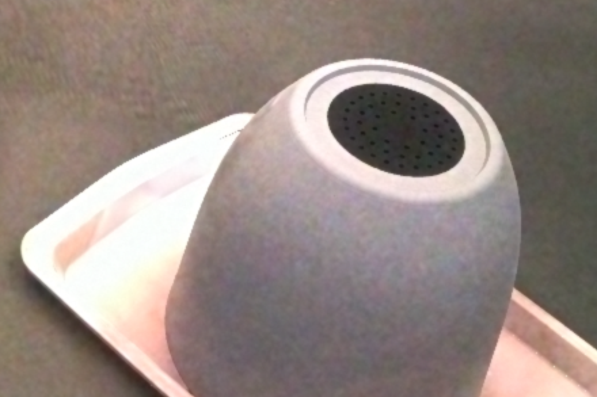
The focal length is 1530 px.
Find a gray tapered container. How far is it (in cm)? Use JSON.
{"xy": [353, 329], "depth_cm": 50.4}
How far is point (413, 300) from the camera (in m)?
0.498
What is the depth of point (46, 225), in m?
0.604
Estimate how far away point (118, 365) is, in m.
0.569
